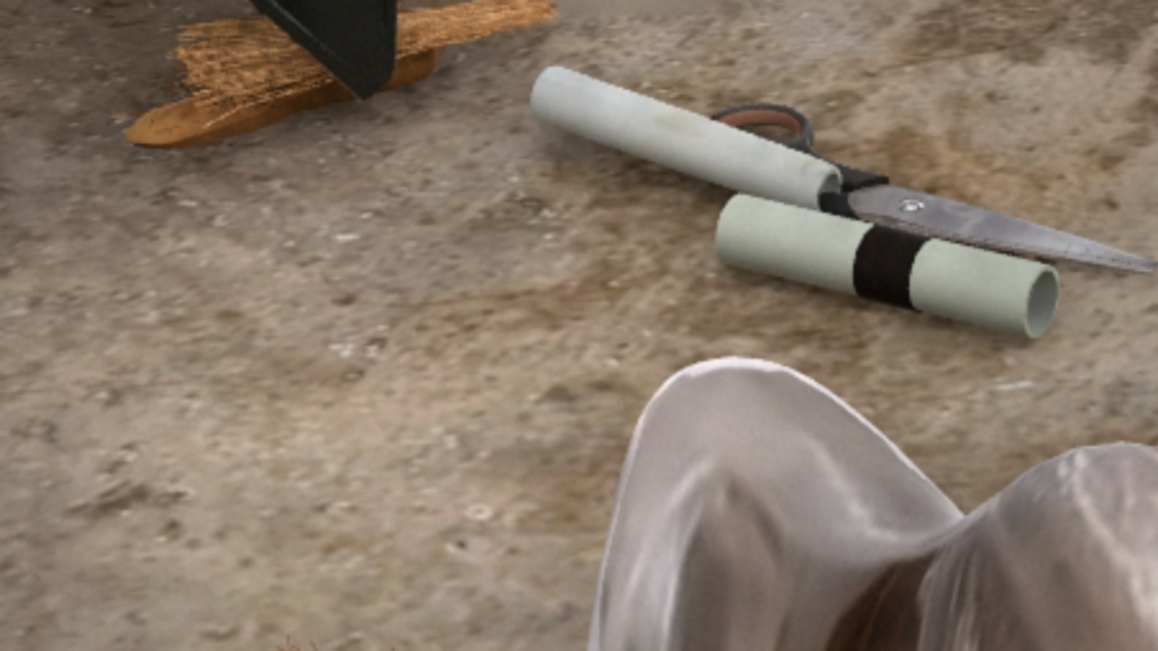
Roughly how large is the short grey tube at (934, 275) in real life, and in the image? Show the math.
Actual span ≈ 8.8 cm
Edges: (717, 226), (1057, 304)
Span in pixels = √((1057 - 717)² + (304 - 226)²) = 349 px
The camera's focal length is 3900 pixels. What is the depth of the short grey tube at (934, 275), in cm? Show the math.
Depth = focal length · actual span / span in pixels = 3900 · 8.8 / 349 = 98.3 cm
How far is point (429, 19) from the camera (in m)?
1.069
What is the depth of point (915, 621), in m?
0.624
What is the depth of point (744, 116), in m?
1.038
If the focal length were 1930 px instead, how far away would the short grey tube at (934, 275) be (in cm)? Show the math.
Depth = focal length · actual span / span in pixels = 1930 · 8.8 / 349 = 48.7 cm
